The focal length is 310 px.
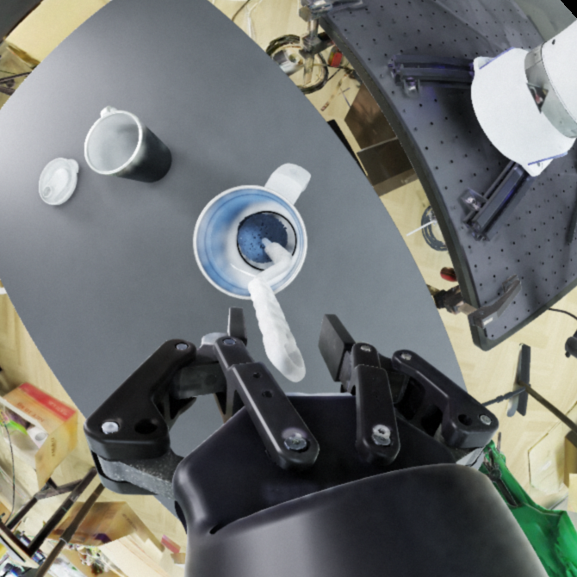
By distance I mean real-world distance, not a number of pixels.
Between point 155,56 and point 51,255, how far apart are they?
0.409m

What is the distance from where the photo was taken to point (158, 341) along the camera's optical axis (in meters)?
0.463

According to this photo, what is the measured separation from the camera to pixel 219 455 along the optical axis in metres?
0.067

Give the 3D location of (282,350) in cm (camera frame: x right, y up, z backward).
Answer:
(-0.2, -2.5, -12.1)

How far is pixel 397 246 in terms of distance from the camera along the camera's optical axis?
1.457ft

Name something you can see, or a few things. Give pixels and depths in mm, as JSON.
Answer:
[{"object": "plastic mug lid", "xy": [61, 170], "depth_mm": 399}, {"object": "cleaning brush", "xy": [257, 245], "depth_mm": 352}]

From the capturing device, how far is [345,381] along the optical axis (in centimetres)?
13.4

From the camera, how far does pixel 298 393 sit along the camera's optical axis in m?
0.099

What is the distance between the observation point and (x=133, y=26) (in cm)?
36.8

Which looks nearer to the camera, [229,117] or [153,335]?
[229,117]

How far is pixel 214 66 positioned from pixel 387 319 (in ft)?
1.595

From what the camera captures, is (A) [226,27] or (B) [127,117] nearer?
(B) [127,117]

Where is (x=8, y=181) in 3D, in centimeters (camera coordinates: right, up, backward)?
(-56.0, 23.7, -40.6)

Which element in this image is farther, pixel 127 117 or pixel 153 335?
pixel 153 335

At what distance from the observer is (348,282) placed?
452 millimetres

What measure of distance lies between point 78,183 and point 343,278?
47.1 cm

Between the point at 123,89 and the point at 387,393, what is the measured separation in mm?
571

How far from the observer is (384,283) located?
453 mm
